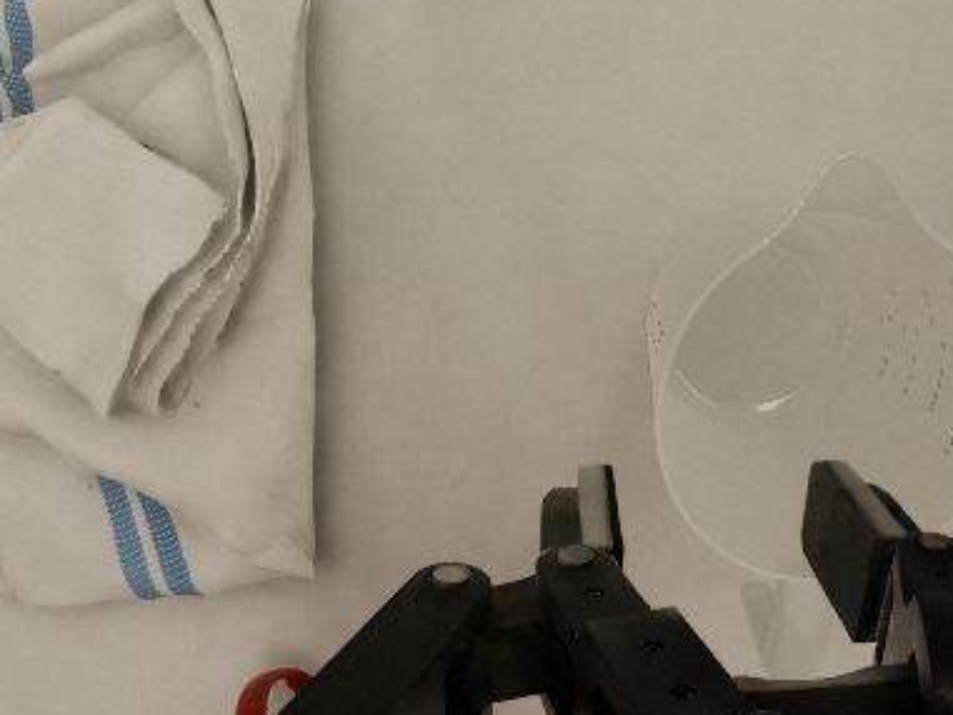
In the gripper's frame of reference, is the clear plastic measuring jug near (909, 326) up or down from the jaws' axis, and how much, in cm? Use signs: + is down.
-2.6
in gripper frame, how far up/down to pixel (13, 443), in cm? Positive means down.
2.4
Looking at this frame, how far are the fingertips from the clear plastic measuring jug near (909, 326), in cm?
8.6
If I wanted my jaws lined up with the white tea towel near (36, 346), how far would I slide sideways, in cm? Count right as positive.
-18.8
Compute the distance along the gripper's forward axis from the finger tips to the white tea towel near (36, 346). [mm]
53
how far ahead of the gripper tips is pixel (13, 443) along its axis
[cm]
7.5
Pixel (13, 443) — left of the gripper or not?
yes
